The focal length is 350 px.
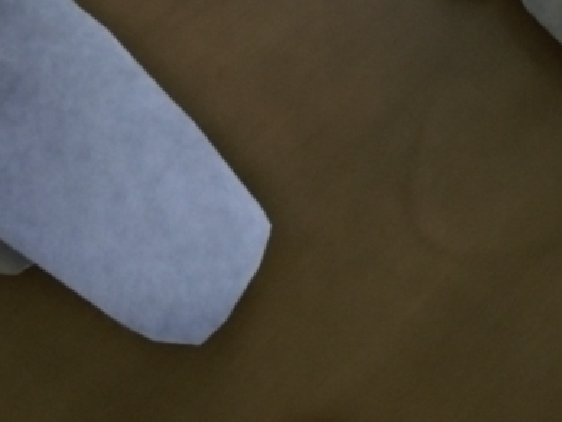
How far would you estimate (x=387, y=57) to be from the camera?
0.11 m

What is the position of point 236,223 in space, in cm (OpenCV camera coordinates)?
(-0.9, 0.3, 8.4)

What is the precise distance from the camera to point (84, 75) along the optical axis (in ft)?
0.31

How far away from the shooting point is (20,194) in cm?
8.4

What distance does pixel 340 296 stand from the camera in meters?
0.10

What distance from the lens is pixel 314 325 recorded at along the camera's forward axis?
9.8 cm

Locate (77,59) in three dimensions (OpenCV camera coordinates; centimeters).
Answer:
(-4.9, -3.7, 9.5)

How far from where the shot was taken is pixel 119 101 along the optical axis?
91 mm

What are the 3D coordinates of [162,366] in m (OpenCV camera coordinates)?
(-0.031, 0.043, 0.100)

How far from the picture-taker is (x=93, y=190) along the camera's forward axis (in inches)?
3.32

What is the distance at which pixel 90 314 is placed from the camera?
10.3 centimetres

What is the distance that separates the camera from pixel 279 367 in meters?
0.10

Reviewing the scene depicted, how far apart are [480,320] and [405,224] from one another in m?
0.04
